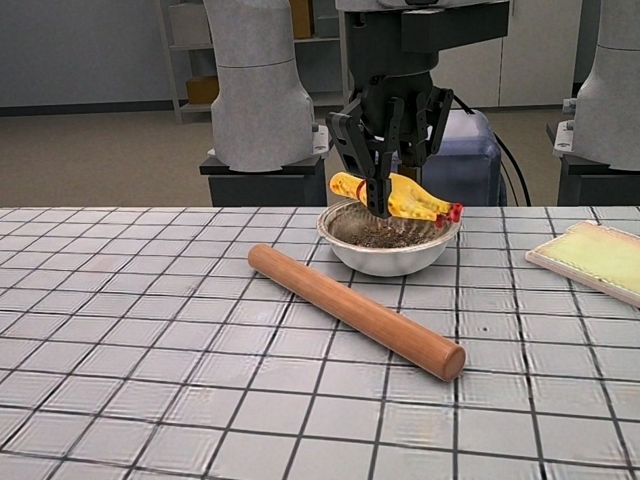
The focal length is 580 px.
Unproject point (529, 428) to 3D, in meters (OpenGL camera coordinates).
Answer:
(0.128, -0.115, -0.357)

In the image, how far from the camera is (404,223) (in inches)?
23.48

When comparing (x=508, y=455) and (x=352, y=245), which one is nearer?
(x=508, y=455)

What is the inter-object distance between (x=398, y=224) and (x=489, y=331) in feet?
0.588

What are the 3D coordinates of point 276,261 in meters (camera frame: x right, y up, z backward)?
(-0.039, -0.019, -0.527)

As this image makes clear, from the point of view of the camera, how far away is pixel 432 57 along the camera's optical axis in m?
0.455

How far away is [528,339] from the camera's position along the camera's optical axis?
0.437 m

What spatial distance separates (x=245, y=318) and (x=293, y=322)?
0.043 meters

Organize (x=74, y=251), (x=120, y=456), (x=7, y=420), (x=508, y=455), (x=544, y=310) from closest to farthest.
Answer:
(x=508, y=455), (x=120, y=456), (x=7, y=420), (x=544, y=310), (x=74, y=251)

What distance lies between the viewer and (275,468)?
1.126 ft

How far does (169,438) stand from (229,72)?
1.766 feet

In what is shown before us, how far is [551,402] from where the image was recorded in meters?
0.375

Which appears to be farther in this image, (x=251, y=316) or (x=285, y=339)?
(x=251, y=316)

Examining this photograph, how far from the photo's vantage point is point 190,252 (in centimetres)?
61.4

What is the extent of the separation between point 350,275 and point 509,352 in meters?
0.170

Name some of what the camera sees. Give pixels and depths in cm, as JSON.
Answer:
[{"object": "pale rectangular slab", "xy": [626, 261], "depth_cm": 50.6}, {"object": "yellow rubber chicken", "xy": [412, 205], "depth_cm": 49.9}, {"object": "wooden rod", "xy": [412, 343], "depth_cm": 40.7}]

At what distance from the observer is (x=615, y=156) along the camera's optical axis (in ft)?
2.361

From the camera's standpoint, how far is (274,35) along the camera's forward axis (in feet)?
2.498
